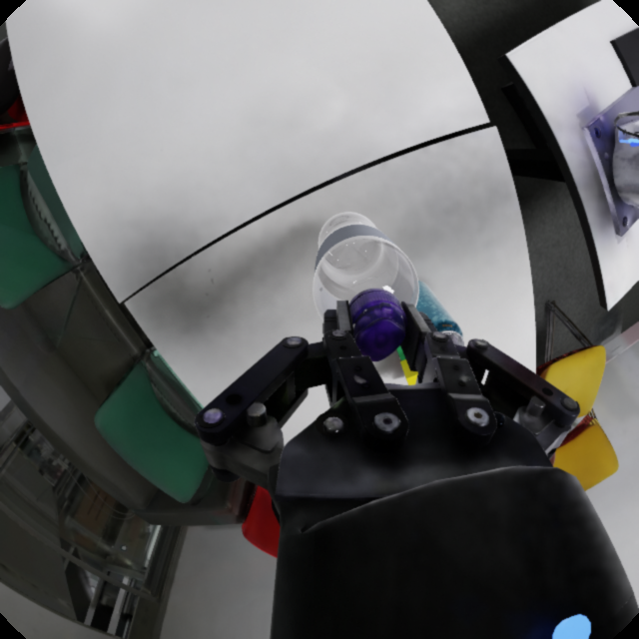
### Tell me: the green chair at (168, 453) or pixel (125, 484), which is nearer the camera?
The green chair at (168, 453)

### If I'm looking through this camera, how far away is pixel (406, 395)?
8.8 centimeters

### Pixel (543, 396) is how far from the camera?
8.3 centimeters

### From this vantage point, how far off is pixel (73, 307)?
89.9 centimeters

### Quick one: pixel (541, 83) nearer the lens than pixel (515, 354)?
Yes

